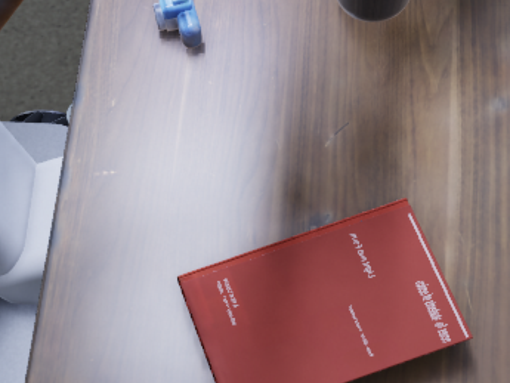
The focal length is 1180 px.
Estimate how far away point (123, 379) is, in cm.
113.7
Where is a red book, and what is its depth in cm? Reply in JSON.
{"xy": [249, 320], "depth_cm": 111.0}
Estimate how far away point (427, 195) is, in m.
1.187
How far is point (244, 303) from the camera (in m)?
1.117
